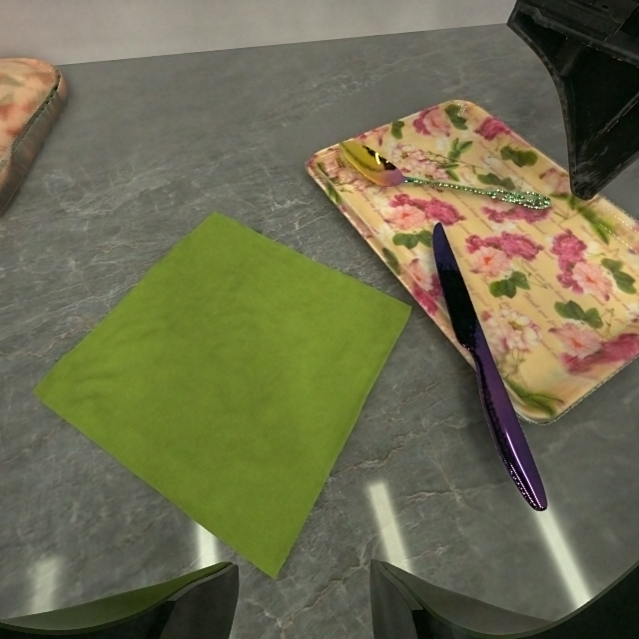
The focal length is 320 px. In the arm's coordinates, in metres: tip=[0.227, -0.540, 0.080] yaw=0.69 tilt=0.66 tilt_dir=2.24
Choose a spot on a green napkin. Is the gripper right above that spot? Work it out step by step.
Green napkin: pixel (277, 397)
Spot straight below the gripper: (307, 517)
Offset right in the picture ≈ -0.022 m
Offset up in the picture ≈ 0.071 m
Picture right, in the arm's axes = (cos(yaw), sin(yaw)) = (cos(0.69), sin(0.69)) = (0.771, 0.637)
Picture up, in the arm's axes = (-sin(yaw), cos(yaw)) = (-0.637, 0.771)
Move = offset right × picture right + offset up × picture up = -0.022 × (0.771, 0.637) + 0.071 × (-0.637, 0.771) = (-0.062, 0.041) m
Goal = tip + move = (0.227, -0.540) + (-0.062, 0.041) = (0.165, -0.499) m
Distance to move = √((-0.062)² + 0.041²) = 0.074 m
Lined up (within 0.02 m)? 0.074 ≥ 0.02, so no
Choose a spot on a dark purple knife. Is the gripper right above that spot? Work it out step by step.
Dark purple knife: pixel (462, 326)
Spot straight below the gripper: (307, 517)
Offset right in the picture ≈ 0.111 m
Offset up in the picture ≈ 0.119 m
Picture right, in the arm's axes = (cos(yaw), sin(yaw)) = (cos(0.69), sin(0.69)) = (0.771, 0.637)
Picture up, in the arm's axes = (-sin(yaw), cos(yaw)) = (-0.637, 0.771)
Move = offset right × picture right + offset up × picture up = 0.111 × (0.771, 0.637) + 0.119 × (-0.637, 0.771) = (0.010, 0.162) m
Goal = tip + move = (0.227, -0.540) + (0.010, 0.162) = (0.237, -0.378) m
Distance to move = √(0.010² + 0.162²) = 0.162 m
Lined up (within 0.02 m)? 0.162 ≥ 0.02, so no
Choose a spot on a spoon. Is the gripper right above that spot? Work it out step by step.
Spoon: pixel (366, 160)
Spot straight below the gripper: (307, 517)
Offset right in the picture ≈ 0.055 m
Offset up in the picture ≈ 0.301 m
Picture right, in the arm's axes = (cos(yaw), sin(yaw)) = (cos(0.69), sin(0.69)) = (0.771, 0.637)
Picture up, in the arm's axes = (-sin(yaw), cos(yaw)) = (-0.637, 0.771)
Move = offset right × picture right + offset up × picture up = 0.055 × (0.771, 0.637) + 0.301 × (-0.637, 0.771) = (-0.149, 0.267) m
Goal = tip + move = (0.227, -0.540) + (-0.149, 0.267) = (0.078, -0.273) m
Distance to move = √((-0.149)² + 0.267²) = 0.306 m
Lined up (within 0.02 m)? 0.306 ≥ 0.02, so no
